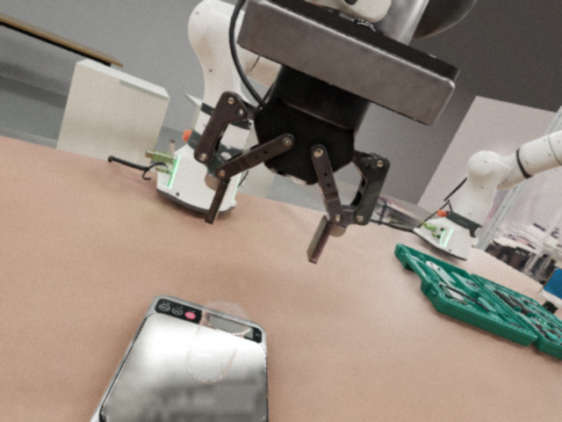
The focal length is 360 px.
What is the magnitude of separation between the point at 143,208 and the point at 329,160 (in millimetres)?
519

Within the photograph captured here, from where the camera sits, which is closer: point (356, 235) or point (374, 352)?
point (374, 352)

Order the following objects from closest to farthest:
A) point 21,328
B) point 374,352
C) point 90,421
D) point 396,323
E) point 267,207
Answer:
point 90,421, point 21,328, point 374,352, point 396,323, point 267,207

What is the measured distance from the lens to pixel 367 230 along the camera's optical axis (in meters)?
1.28

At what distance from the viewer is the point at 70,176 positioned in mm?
703

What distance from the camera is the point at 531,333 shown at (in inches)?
31.69

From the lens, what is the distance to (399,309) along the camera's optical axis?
0.75 meters

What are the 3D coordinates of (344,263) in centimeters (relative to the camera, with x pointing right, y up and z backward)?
(15.5, -12.7, -87.1)

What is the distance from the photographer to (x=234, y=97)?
26.7cm

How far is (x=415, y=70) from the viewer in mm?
189

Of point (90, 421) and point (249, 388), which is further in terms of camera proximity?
point (249, 388)

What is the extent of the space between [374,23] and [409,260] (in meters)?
0.85

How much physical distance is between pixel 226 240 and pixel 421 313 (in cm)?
44.4

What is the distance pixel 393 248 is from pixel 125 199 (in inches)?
33.77

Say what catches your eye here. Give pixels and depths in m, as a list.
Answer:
- green toolbox [539,319]: 0.975 m
- small clear cup [211,343]: 0.319 m

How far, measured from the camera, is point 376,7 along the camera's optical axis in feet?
0.72

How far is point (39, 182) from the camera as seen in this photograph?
0.63 metres

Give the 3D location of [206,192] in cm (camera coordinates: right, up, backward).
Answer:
(-15.5, 3.9, -74.9)
